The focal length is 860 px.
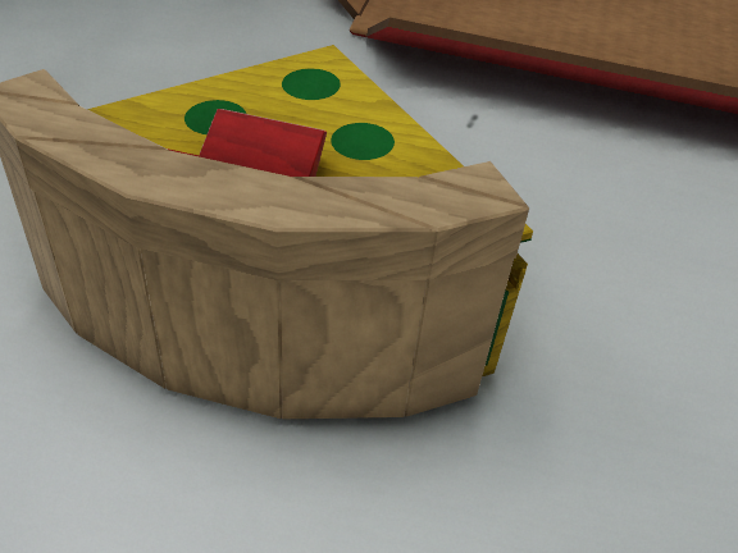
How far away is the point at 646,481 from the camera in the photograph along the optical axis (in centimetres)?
16.0

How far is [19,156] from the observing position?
5.44 inches

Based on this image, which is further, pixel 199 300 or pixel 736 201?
pixel 736 201

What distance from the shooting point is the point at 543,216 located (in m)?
0.207

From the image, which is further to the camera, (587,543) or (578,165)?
(578,165)

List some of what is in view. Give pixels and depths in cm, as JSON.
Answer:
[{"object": "toy", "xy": [424, 282], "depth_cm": 13.6}]

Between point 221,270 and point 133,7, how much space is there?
154 millimetres

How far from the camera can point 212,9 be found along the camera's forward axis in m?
0.260

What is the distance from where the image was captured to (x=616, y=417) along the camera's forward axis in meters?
0.169

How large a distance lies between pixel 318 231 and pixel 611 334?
8.5cm

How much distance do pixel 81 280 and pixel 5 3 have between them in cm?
14.0

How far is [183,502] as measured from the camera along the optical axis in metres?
0.150

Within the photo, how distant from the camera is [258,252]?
0.129 metres

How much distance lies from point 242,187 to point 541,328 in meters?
0.081

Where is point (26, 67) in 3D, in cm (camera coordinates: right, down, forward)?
(-9.4, -5.7, 23.3)

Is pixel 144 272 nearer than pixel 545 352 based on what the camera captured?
Yes

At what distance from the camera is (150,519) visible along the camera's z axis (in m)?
0.148

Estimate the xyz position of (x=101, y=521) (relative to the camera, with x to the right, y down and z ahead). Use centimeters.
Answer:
(-4.6, 4.2, 14.7)
